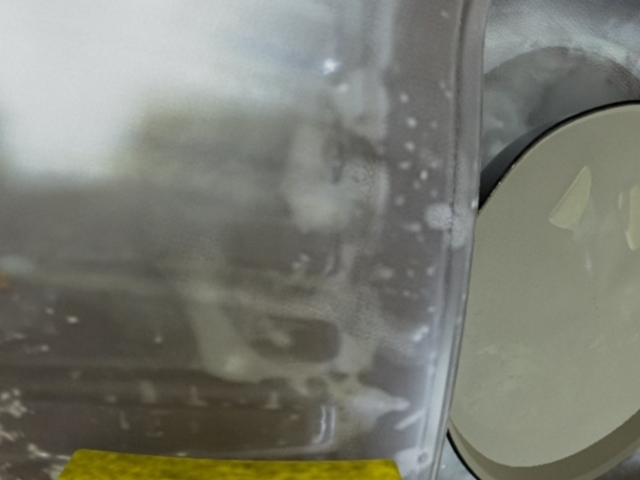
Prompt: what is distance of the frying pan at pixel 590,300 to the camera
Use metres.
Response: 0.242 metres

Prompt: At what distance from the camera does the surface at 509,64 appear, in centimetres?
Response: 23.0 centimetres

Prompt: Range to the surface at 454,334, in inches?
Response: 5.3 inches

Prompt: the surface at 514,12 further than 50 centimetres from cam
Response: no

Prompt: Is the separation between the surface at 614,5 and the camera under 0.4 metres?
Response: yes

